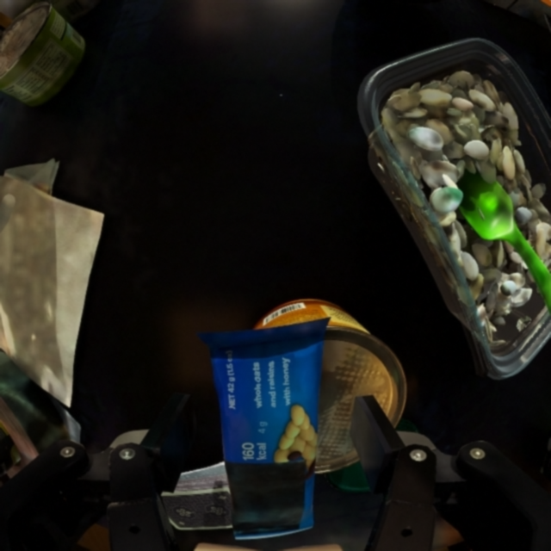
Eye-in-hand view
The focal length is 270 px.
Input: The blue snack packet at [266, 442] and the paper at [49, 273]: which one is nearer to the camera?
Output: The blue snack packet
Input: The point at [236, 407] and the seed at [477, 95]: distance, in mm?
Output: 208 mm
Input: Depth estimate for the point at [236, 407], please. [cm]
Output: 10.1 cm
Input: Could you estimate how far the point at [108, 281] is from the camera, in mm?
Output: 169 mm
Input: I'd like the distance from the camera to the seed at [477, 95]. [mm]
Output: 105 mm
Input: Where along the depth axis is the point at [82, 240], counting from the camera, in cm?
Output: 16.0 cm
